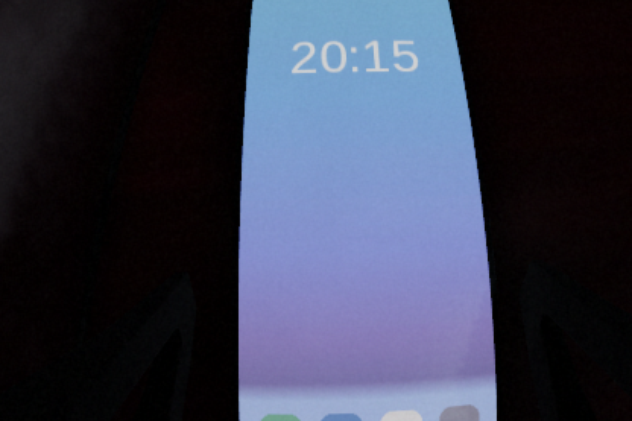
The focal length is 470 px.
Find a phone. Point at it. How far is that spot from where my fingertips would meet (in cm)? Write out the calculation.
Where the fingertips would meet: at (361, 286), depth ≈ 11.9 cm
Phone: at (403, 288), depth ≈ 12.8 cm
Ahead = object depth - fingertip depth = 12.8 - 11.9 = 0.9 cm
Right of the fingertips ≈ 1.2 cm
Down from the fingertips ≈ 0.3 cm
Straight-line distance = sqrt(ahead^2 + right^2 + down^2) = sqrt(0.9^2 + 1.2^2 + 0.3^2) = 1.5 cm
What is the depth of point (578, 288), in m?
0.094
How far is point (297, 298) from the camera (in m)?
0.127
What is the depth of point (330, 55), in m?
0.152
